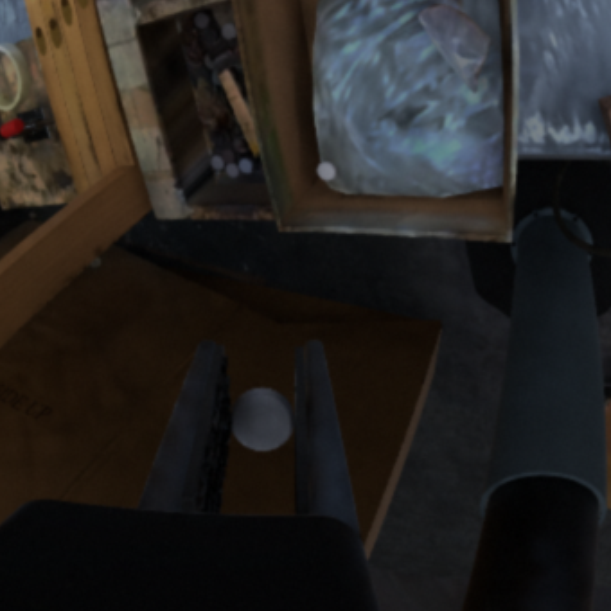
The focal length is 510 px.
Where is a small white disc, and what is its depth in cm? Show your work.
Position in the image: (265, 407)
Edge pixels: (262, 388), (262, 450)
Apparent span = 450 - 388 = 62 px
Actual span ~ 1.6 cm
Distance = focal length * actual span / apparent span = 510 * 1.6 / 62 = 13.2 cm
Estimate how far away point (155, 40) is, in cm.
43.0
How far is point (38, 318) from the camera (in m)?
1.412
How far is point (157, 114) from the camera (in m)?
0.452
